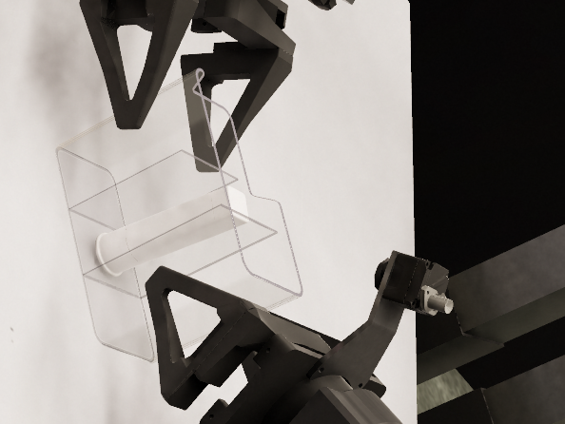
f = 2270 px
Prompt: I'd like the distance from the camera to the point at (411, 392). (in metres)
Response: 1.56

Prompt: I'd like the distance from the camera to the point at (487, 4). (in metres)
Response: 2.85

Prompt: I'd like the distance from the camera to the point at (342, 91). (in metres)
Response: 1.69

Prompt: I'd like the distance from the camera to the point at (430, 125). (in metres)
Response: 2.97

